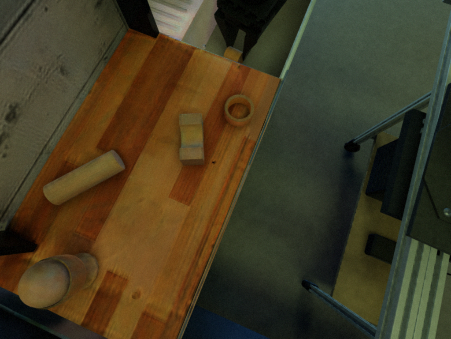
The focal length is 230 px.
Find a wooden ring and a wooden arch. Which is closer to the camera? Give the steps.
Wooden ring: pixel (245, 99), depth ≈ 31.6 cm
Wooden arch: pixel (189, 150), depth ≈ 28.3 cm
Compare the depths: 28.3 < 31.6
Answer: wooden arch
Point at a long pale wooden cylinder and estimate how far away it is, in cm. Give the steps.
Pixel: (101, 167)
Opposite edges: (78, 167), (89, 188)
Span in the image = sqrt((89 - 78)^2 + (188 - 167)^2) = 24 px
True span ≈ 2.9 cm
Depth = focal length * true span / span in the image = 230 * 2.9 / 24 = 27.8 cm
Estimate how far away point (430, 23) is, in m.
1.035
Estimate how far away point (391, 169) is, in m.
0.286
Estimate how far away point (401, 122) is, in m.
0.924
